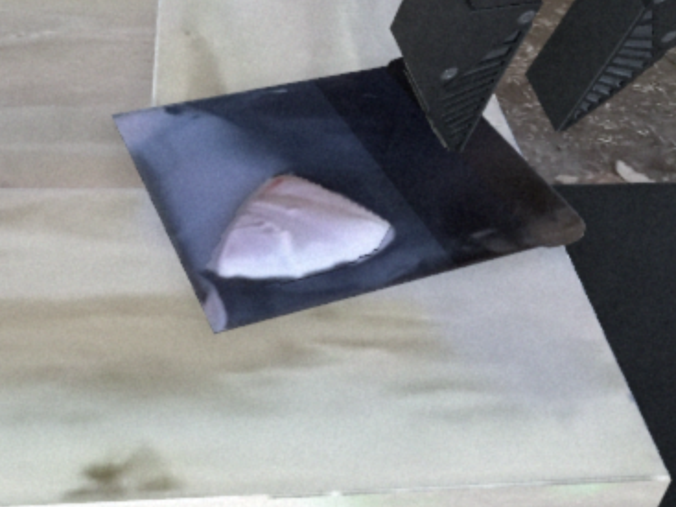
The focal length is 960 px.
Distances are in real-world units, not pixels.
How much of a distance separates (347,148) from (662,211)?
77.1 centimetres

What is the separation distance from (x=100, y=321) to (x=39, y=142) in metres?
0.119

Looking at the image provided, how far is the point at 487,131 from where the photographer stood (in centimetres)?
36.2

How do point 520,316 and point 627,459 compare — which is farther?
point 520,316

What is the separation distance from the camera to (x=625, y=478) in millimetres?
256

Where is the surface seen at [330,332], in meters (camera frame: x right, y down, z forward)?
(-0.002, 0.024, 0.288)

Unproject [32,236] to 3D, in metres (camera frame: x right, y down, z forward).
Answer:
(-0.099, -0.005, 0.310)

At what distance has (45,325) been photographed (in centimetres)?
28.1

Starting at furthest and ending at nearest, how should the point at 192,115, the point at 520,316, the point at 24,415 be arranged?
the point at 192,115
the point at 520,316
the point at 24,415

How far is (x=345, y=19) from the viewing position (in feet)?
1.451

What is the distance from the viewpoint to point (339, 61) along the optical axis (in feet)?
1.352

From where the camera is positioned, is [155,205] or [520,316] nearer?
[520,316]

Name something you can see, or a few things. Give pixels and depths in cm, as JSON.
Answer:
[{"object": "dark rectangular scraper", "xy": [308, 129], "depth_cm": 36.4}]

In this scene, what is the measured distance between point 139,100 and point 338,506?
8.56 inches

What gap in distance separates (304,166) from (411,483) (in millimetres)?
136

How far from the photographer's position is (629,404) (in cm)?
27.6

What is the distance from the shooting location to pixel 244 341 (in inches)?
11.12

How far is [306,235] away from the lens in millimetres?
309
